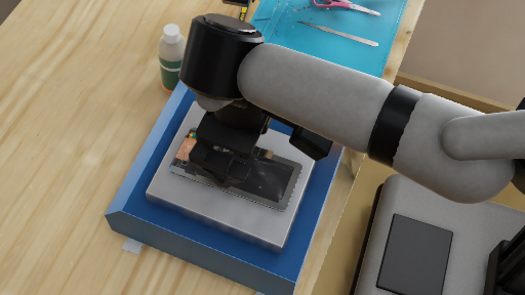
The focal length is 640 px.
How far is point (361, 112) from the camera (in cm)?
48.7
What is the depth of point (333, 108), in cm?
49.5
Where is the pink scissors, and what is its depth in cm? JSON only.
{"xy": [350, 6], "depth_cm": 113.5}
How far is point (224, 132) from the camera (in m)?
0.69
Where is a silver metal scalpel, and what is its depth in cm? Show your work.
Location: (358, 40)
Edge pixels: (298, 21), (377, 45)
Size in pixels = sqrt((377 - 298)**2 + (45 - 21)**2) = 83 px
Physical size ~ 14.2 cm
Distance = focal length * physical size / size in pixels = 640 * 14.2 / 83 = 109.5 cm
